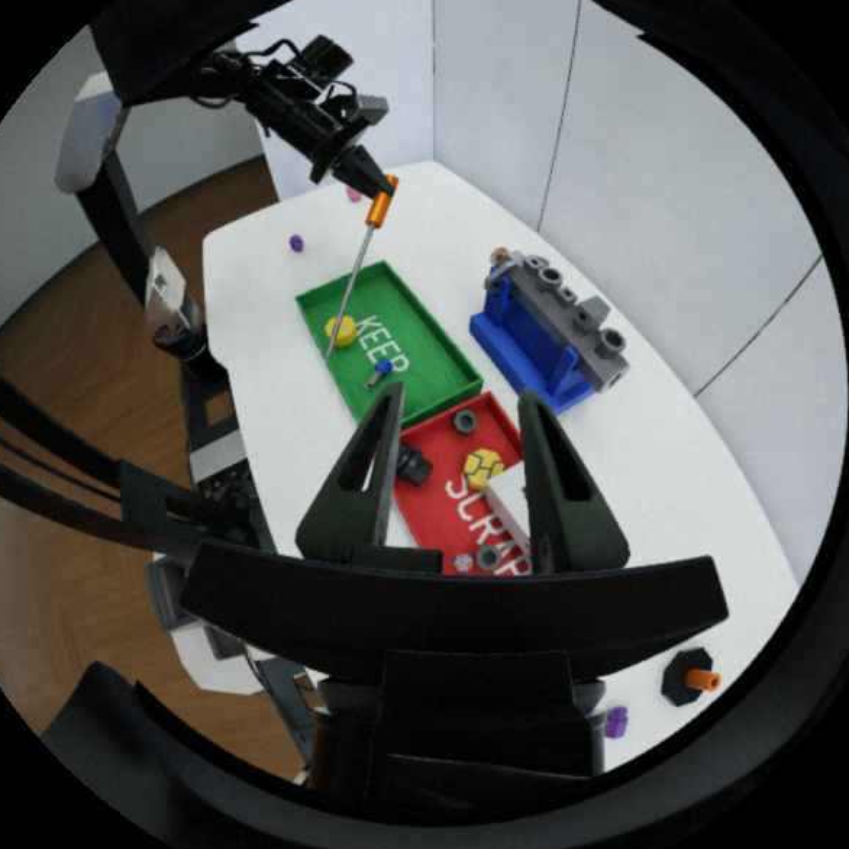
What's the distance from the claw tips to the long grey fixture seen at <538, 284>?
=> 26.0 cm
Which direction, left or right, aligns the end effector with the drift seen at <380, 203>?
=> left
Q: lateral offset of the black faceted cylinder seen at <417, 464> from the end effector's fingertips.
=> 2.6 cm to the left
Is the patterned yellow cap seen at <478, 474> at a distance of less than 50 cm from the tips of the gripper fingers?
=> yep
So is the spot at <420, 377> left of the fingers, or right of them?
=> left
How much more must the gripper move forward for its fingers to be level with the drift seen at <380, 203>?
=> 30.9 cm
